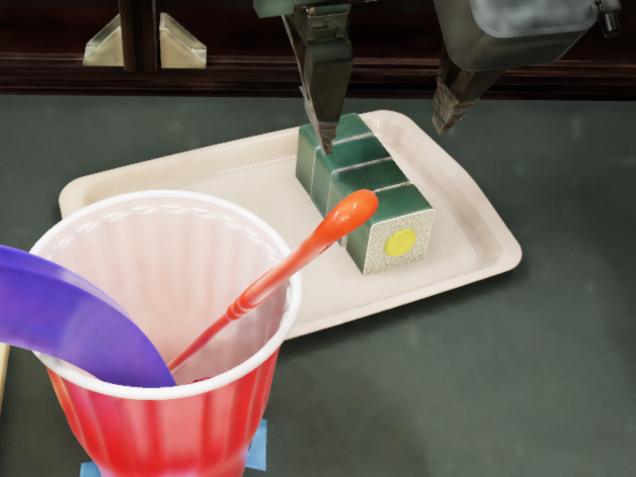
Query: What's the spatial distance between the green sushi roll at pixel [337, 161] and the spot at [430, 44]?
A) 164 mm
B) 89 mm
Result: A
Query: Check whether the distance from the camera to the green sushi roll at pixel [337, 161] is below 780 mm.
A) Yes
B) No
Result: A
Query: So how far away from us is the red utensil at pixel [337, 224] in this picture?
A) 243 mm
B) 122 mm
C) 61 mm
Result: A
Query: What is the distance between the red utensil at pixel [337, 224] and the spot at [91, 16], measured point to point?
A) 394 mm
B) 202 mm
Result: A
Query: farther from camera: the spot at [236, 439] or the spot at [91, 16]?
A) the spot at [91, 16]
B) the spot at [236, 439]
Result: A
